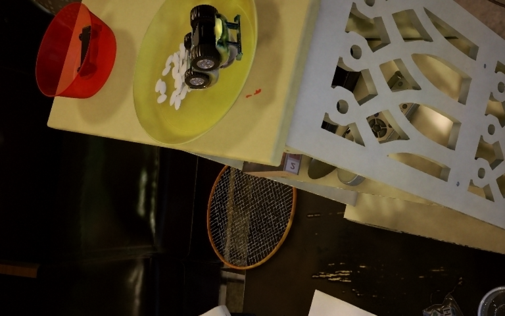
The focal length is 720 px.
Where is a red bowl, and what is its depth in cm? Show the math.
Pixel: (51, 64)
Edges: (63, 96), (91, 12)
Apparent size = sqrt((91 - 63)**2 + (96 - 12)**2) = 89 px
Real size ~ 10.5 cm
Distance from the camera = focal length * real size / apparent size = 720 * 10.5 / 89 = 84.9 cm
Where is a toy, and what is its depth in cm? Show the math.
Pixel: (204, 43)
Edges: (212, 6), (214, 85)
Apparent size = sqrt((214 - 212)**2 + (85 - 6)**2) = 79 px
Real size ~ 7.7 cm
Distance from the camera = focal length * real size / apparent size = 720 * 7.7 / 79 = 70.2 cm
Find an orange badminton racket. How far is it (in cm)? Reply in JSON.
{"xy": [265, 259], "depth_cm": 162.1}
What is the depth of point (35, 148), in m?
2.311
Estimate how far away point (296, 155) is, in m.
1.051
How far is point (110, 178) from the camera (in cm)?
212.3
